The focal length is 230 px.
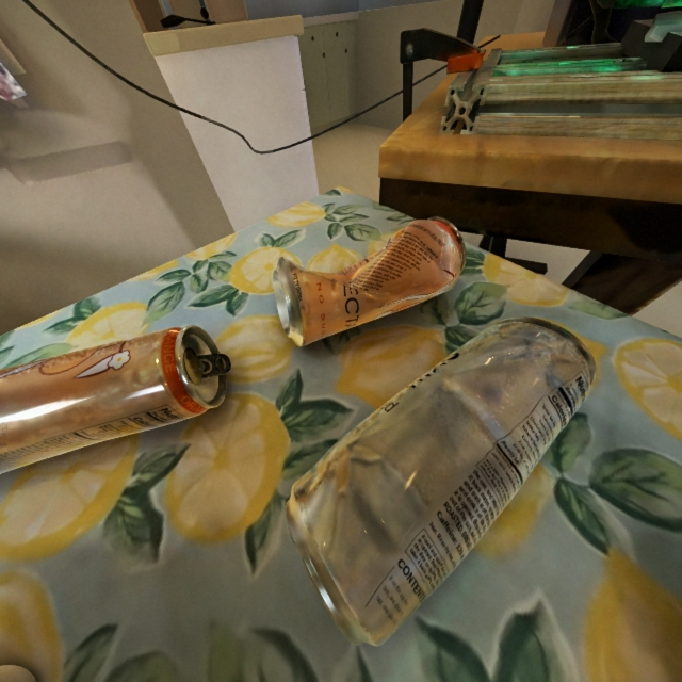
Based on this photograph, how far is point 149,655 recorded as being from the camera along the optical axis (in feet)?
0.327

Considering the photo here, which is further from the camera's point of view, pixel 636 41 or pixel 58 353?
pixel 636 41

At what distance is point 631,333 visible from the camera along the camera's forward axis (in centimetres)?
17.5

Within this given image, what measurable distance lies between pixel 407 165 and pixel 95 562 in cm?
39.6

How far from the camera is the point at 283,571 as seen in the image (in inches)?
4.41

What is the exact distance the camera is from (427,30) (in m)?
0.263

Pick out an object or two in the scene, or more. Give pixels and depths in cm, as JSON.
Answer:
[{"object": "silver can", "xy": [380, 502], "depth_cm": 8.1}, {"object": "orange can", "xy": [428, 252], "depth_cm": 17.1}]

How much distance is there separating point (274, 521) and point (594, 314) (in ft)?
0.892

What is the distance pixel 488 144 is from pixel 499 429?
28.8cm

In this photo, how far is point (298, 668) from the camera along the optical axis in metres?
0.095

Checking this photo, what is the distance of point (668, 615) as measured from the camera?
0.097 meters

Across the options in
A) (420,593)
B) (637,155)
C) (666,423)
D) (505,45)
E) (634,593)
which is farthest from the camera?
(505,45)

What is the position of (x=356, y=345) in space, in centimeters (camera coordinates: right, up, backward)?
(1.2, -0.4, -18.5)

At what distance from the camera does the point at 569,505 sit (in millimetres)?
119

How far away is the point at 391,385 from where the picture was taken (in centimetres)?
16.4

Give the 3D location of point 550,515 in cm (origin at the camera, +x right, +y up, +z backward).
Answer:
(10.5, -8.7, -11.7)

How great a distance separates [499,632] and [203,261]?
35.2 cm

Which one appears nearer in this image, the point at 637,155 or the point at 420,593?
the point at 420,593
